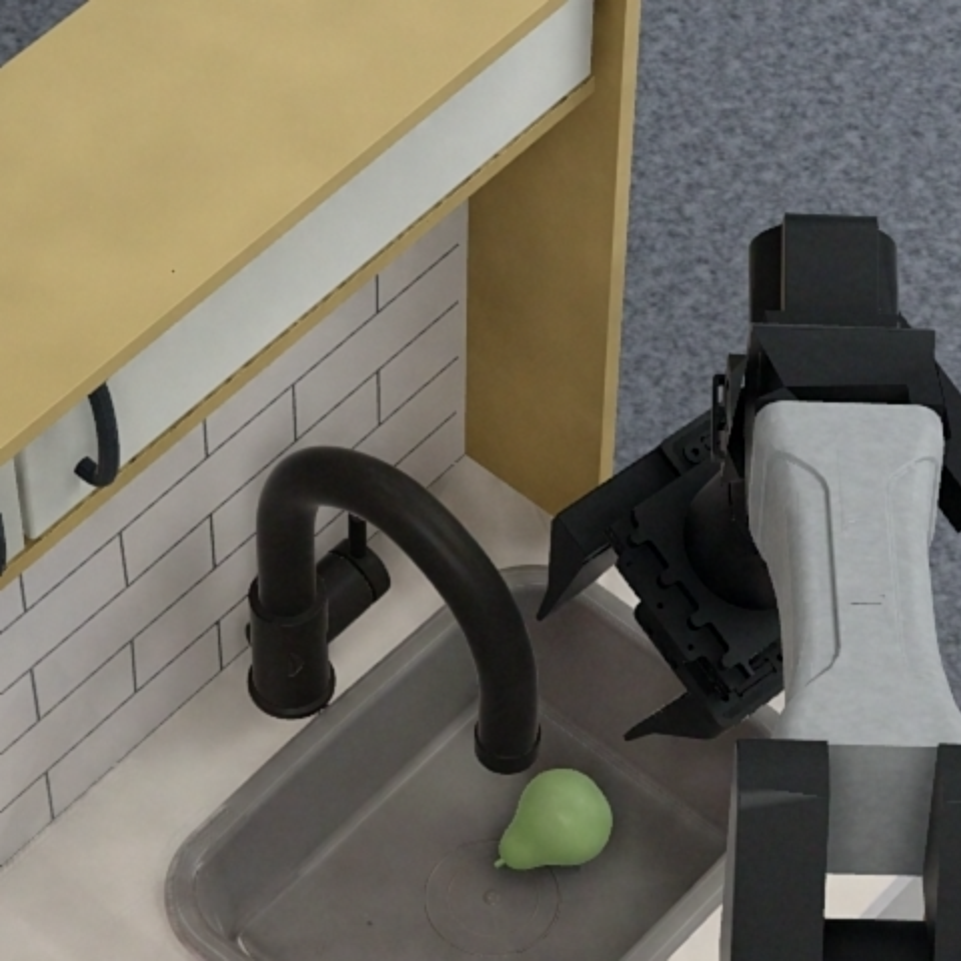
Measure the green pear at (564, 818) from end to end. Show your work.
Actual size ≈ 4.1 cm
Edges: (515, 818), (612, 818)
Apparent size = 612 - 515 = 97 px
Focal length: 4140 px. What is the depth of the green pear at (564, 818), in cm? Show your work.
Distance from the camera = focal length × actual size / apparent size = 4140 × 4.1 / 97 = 175.0 cm
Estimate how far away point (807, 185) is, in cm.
277.9
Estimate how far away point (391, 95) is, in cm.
136.7
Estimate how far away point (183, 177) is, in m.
1.340
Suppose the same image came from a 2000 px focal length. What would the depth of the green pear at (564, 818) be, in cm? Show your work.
Distance from the camera = focal length × actual size / apparent size = 2000 × 4.1 / 97 = 84.5 cm
